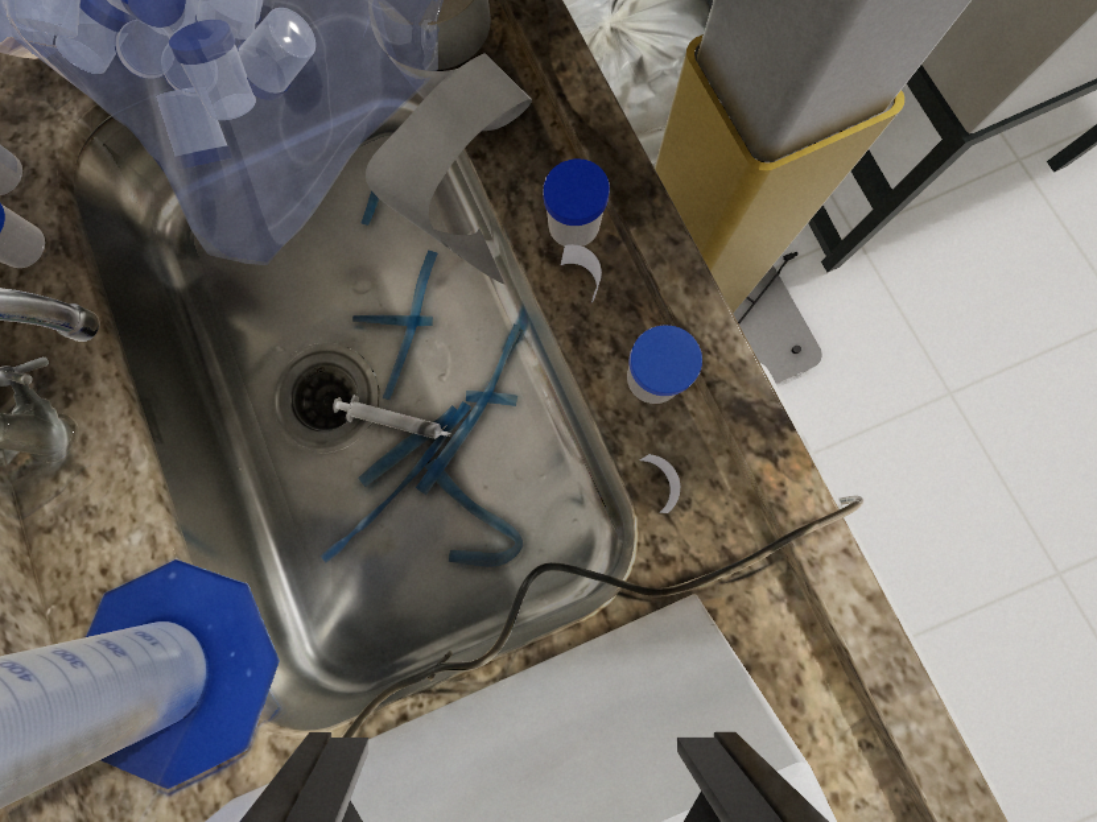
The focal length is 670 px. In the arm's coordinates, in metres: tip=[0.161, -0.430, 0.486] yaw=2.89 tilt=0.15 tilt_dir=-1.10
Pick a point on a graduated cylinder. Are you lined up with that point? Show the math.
Graduated cylinder: pixel (196, 653)
Spot straight below the gripper: (548, 581)
Error right in the image ~ -0.236 m
Error up in the image ~ -0.035 m
Image right, in the arm's axes = (cos(yaw), sin(yaw)) = (cos(2.89), sin(2.89)) = (-0.969, 0.249)
Image up, in the arm's axes = (-sin(yaw), cos(yaw)) = (-0.249, -0.969)
Move = error right * image right + error up * image up = -0.236 * (-0.969, 0.249) + (-0.035) * (-0.249, -0.969) = (0.237, -0.025) m
Goal = tip + move = (0.161, -0.430) + (0.237, -0.025) = (0.398, -0.455) m
Distance to move = sqrt(0.237**2 + (-0.025)**2) = 0.238 m
Lined up (within 0.02 m)? 0.238 >= 0.02, so no
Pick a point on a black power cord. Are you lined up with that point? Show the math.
Black power cord: pixel (708, 578)
Spot straight below the gripper: (548, 581)
Error right in the image ~ 0.107 m
Error up in the image ~ 0.016 m
Image right, in the arm's axes = (cos(yaw), sin(yaw)) = (cos(2.89), sin(2.89)) = (-0.969, 0.249)
Image up, in the arm's axes = (-sin(yaw), cos(yaw)) = (-0.249, -0.969)
Move = error right * image right + error up * image up = 0.107 * (-0.969, 0.249) + 0.016 * (-0.249, -0.969) = (-0.108, 0.011) m
Goal = tip + move = (0.161, -0.430) + (-0.108, 0.011) = (0.053, -0.419) m
Distance to move = sqrt((-0.108)**2 + 0.011**2) = 0.109 m
Lined up (within 0.02 m)? 0.109 >= 0.02, so no
